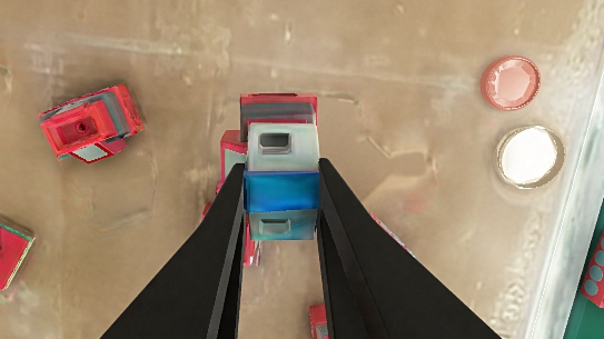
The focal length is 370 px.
Q: To grasp the round cap at (526,151), what opening width is needed in meters?
A: Roughly 0.042 metres
Q: Jaw opening for the pink cap at (498,90) in meters?
A: Roughly 0.033 metres
Q: Which is nearer to the camera, would you say: the red block at (104,115) or the round cap at (526,151)?
A: The red block
Q: How much is the distance from the red block at (104,115) to the pink cap at (498,90) in meters?
A: Roughly 0.222 metres
